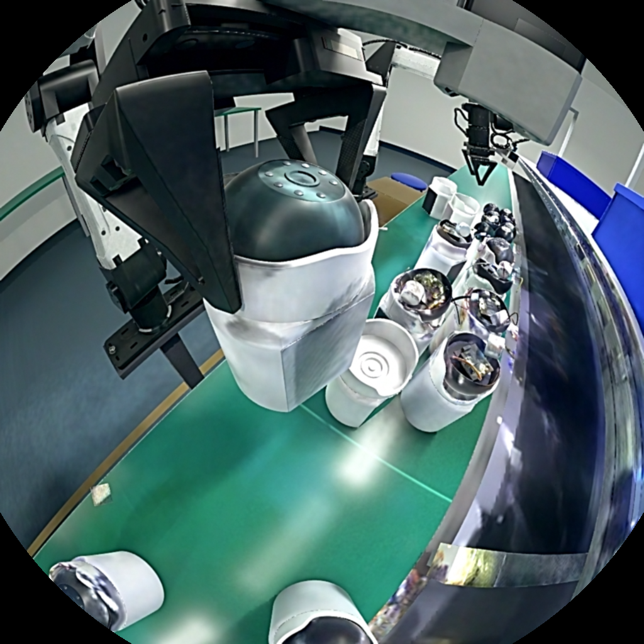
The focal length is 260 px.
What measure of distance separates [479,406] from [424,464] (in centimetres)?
14.1

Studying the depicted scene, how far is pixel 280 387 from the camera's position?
0.134 m

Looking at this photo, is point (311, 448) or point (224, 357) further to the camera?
point (224, 357)

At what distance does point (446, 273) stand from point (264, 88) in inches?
17.74

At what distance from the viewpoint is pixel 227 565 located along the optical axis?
18.9 cm

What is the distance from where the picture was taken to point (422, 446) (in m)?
0.307

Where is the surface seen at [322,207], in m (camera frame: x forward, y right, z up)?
(0.084, 0.000, 0.040)

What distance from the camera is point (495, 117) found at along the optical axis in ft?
1.241

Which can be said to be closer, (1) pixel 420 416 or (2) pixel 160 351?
(1) pixel 420 416

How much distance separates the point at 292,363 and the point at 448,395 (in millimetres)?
210

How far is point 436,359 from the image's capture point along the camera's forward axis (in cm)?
26.4

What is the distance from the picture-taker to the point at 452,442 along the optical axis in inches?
12.25

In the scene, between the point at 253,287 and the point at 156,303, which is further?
the point at 156,303

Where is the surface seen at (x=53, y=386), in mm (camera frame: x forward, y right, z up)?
(881, -1565, -376)

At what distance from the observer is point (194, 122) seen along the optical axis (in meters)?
0.035

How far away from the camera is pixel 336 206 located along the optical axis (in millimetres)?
88

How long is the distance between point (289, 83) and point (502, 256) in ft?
1.681
